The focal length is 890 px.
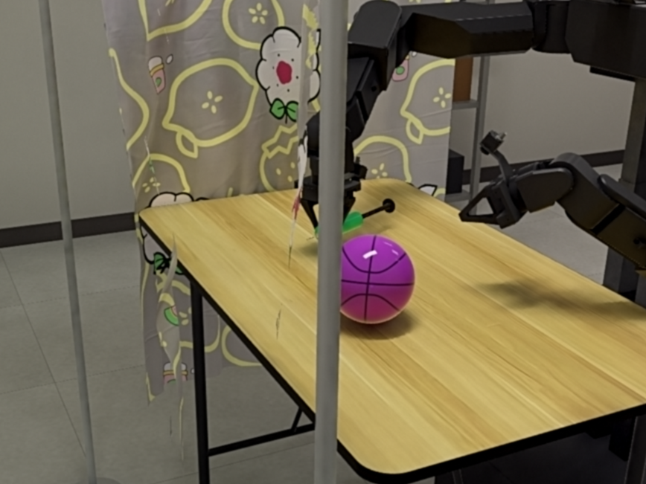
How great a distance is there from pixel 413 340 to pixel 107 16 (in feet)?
2.625

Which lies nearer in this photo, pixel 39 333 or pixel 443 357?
pixel 443 357

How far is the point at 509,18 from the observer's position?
169.4 cm

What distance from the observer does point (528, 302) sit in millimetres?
1413

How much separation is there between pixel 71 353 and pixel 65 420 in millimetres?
396

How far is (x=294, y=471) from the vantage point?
2.217 meters

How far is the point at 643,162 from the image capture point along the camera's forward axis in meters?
1.728

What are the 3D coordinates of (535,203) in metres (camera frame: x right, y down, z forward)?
(0.316, -0.057, 1.322)

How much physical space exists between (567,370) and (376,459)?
34.7 cm

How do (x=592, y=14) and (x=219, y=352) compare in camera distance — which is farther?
(x=219, y=352)

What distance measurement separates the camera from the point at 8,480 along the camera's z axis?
2.166 metres

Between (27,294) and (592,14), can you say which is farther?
(27,294)

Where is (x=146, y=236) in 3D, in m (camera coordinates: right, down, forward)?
(-0.361, -0.010, 1.834)

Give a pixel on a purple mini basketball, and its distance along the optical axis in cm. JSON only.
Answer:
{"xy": [376, 279], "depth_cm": 125.9}

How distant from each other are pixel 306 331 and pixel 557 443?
870 millimetres

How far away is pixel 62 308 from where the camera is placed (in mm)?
3096

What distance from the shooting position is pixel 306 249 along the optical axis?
5.305 ft

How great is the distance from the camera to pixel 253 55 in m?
1.814
